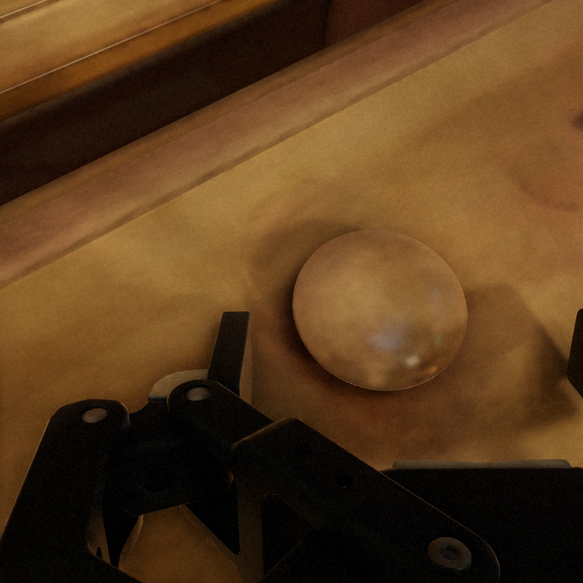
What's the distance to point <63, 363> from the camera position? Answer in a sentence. In this image, the depth of point <63, 363> is roughly 6.4 inches.
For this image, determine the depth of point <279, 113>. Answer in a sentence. From where the picture was taken, point <279, 113> is about 8.2 inches away.
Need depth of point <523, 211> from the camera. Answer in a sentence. The camera sees point <523, 211> at a depth of 7.5 inches.
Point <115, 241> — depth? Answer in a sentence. Measured from the camera, point <115, 241> is 7.1 inches away.
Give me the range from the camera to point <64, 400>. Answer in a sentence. Measured from the camera, point <64, 400> is 6.2 inches away.
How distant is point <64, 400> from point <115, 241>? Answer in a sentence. distance from point <115, 241> to point <64, 400> is roughly 1.9 inches
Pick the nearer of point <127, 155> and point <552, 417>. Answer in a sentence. Out of point <127, 155> and point <552, 417>, closest to the camera is point <552, 417>.
